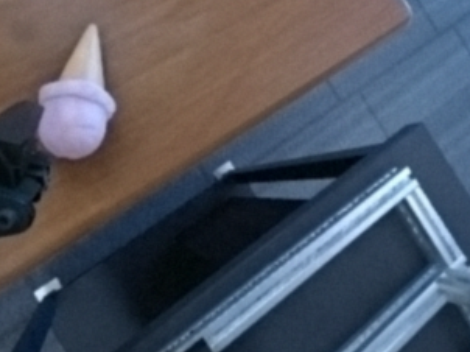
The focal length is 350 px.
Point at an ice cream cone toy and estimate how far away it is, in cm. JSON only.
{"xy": [80, 134], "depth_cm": 17.9}
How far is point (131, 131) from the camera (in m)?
0.224
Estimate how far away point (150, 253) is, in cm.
74.6
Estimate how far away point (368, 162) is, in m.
0.328
